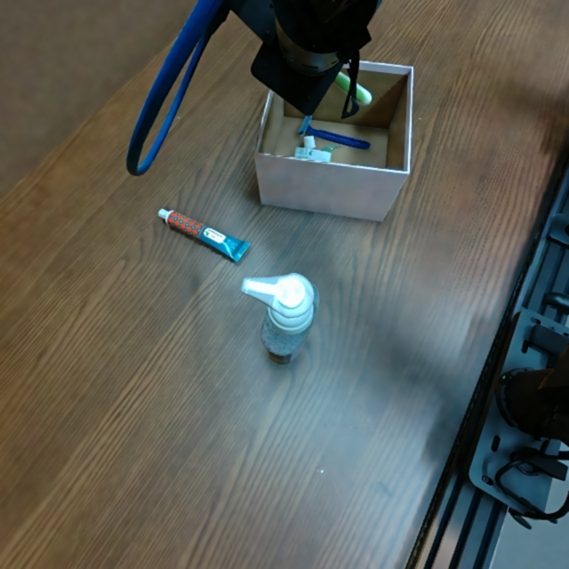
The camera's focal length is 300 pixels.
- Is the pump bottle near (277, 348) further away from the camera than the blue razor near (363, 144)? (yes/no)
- no
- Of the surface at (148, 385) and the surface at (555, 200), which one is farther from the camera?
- the surface at (555, 200)
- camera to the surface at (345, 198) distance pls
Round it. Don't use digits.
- forty-one centimetres
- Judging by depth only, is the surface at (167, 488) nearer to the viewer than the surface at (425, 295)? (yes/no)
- yes
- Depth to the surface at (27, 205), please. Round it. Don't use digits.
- forty-seven centimetres
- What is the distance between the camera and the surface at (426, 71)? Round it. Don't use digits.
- fifty-six centimetres
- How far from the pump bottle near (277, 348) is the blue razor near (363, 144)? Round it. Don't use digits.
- thirty-seven centimetres
